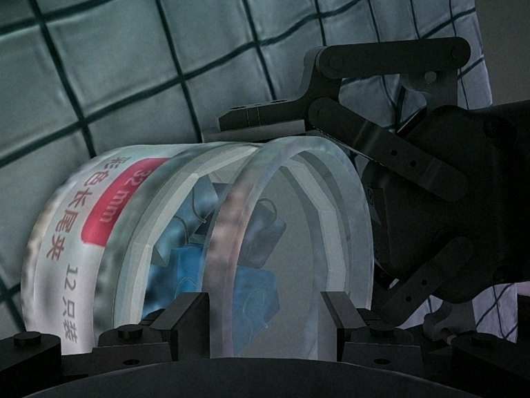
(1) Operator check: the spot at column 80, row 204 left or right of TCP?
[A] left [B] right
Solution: A
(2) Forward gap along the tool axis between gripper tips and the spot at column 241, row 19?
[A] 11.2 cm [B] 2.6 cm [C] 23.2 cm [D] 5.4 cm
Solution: A
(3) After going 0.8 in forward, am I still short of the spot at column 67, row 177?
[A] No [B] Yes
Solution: B
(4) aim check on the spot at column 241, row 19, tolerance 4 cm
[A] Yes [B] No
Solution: B
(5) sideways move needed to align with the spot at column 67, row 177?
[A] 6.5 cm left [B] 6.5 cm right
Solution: A
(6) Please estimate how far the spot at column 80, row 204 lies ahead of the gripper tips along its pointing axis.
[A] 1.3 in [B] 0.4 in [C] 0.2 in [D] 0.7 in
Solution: A
